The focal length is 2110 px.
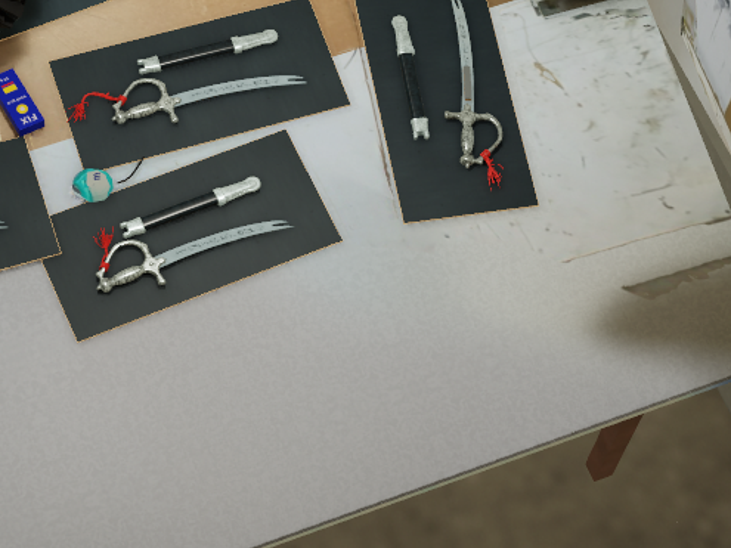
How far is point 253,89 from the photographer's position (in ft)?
13.099

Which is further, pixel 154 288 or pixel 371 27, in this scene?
pixel 371 27

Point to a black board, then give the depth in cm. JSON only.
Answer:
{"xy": [214, 216], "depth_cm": 386.7}

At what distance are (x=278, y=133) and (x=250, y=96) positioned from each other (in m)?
0.096

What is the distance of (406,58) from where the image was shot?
13.225ft

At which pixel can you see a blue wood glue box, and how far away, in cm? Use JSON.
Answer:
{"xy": [19, 108], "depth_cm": 390.9}

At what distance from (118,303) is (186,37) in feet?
1.893

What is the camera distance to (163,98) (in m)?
3.950

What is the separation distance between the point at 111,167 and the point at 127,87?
17.5cm

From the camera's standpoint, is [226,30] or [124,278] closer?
[124,278]

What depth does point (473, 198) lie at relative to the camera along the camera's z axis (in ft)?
12.875

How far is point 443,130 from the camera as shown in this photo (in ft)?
13.071

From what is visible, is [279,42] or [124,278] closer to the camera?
[124,278]

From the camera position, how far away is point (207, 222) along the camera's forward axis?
3860 mm

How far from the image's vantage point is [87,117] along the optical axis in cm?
393.9

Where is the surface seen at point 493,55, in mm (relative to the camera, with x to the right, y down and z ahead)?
(247, -421, 4066)

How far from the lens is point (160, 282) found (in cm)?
378.2

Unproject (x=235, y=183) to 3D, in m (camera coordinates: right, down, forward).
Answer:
(-0.240, -0.166, 3.887)

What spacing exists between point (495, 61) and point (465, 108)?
0.439ft
